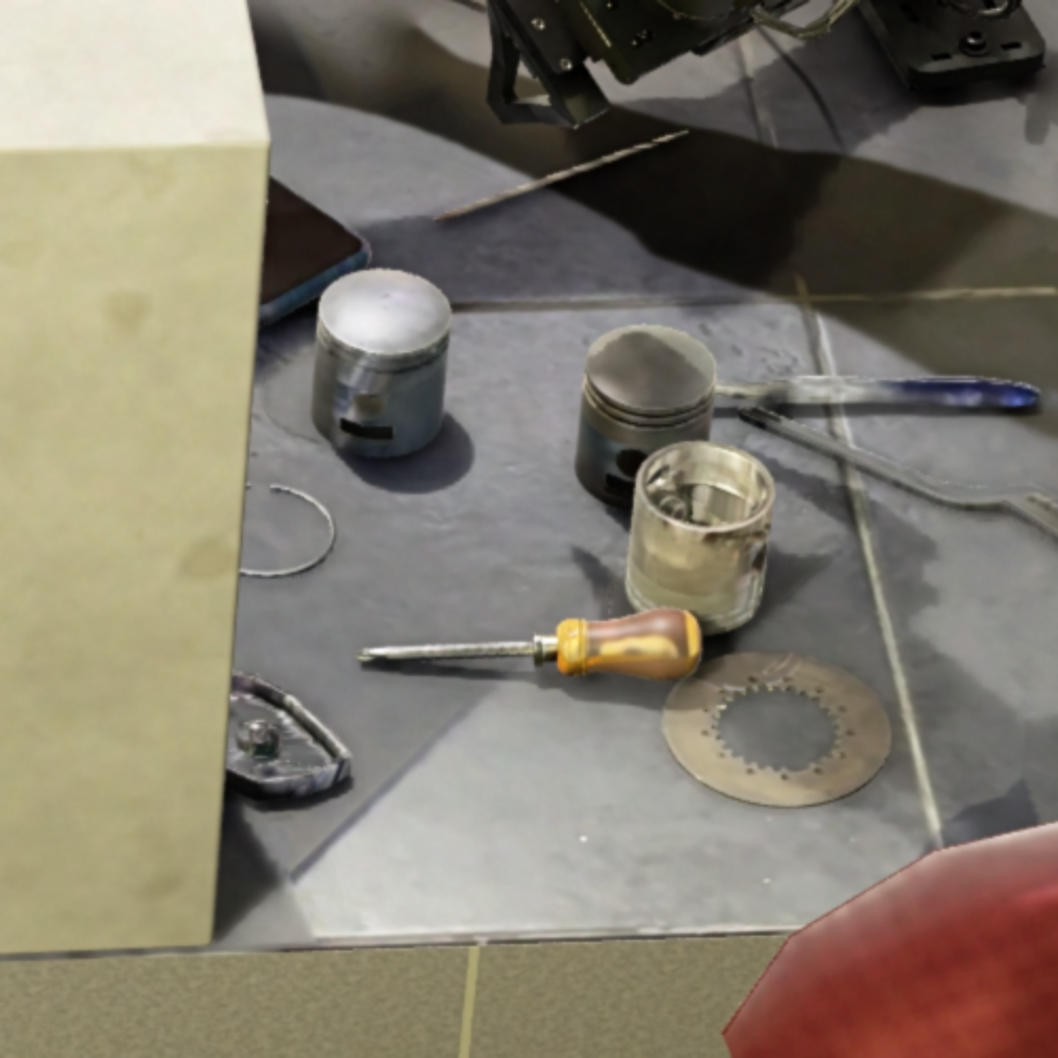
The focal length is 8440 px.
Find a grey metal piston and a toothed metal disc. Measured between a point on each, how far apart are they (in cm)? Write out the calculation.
Grey metal piston: pixel (400, 338), depth ~ 366.0 cm
Toothed metal disc: pixel (862, 765), depth ~ 355.8 cm
Gap across the image ~ 26.5 cm
Depth gap = 366.0 - 355.8 = 10.2 cm
Distance = sqrt(gap across the image**2 + depth gap**2) = sqrt(26.5**2 + 10.2**2) = 28.4 cm
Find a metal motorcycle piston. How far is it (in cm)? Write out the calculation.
Pixel: (659, 406)
Opposite edges: (580, 410), (711, 426)
Size in the image = sqrt((711 - 580)**2 + (426 - 410)**2) = 132 px
Real size ~ 5.7 cm
Distance = focal length * real size / size in the image = 8440 * 5.7 / 132 = 364.5 cm
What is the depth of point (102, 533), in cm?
329.2
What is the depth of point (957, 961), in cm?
301.0
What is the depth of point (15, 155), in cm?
317.0
